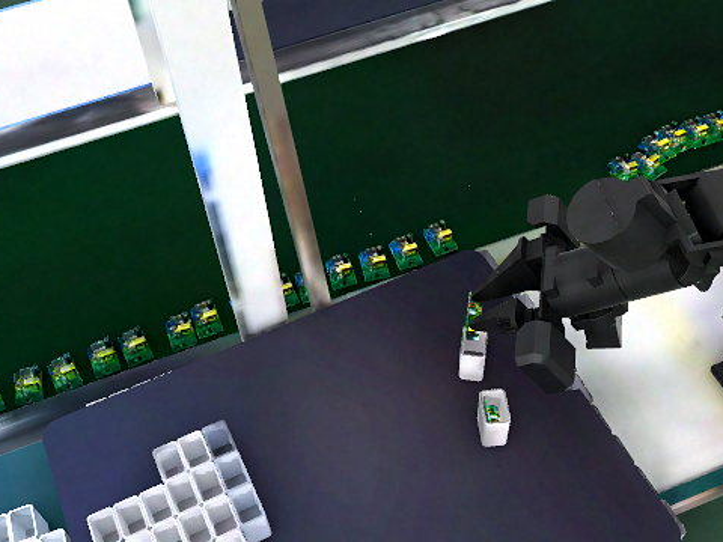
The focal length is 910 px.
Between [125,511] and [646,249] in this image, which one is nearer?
[646,249]

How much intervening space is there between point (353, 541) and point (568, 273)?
31.6 cm

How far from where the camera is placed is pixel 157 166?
1.258 metres

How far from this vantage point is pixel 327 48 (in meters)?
1.364

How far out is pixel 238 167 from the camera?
0.804 m

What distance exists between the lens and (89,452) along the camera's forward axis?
91.6 centimetres

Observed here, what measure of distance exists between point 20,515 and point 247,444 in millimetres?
235

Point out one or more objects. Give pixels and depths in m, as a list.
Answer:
- empty case (106, 527): 0.851 m
- green circuit board (651, 167): 1.195 m
- white case (499, 435): 0.882 m

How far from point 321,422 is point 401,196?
386mm

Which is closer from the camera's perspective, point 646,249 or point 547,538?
point 646,249

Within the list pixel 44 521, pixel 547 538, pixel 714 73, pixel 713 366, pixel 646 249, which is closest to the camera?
pixel 646 249

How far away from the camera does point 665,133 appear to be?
1234mm

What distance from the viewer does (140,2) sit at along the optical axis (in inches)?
46.10

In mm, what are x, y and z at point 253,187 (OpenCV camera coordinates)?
(-98, -76, 829)

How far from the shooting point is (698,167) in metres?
1.206

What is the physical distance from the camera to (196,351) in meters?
1.051

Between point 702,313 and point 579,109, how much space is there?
0.372 meters

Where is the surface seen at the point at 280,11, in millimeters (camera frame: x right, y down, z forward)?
(-126, -405, 1418)
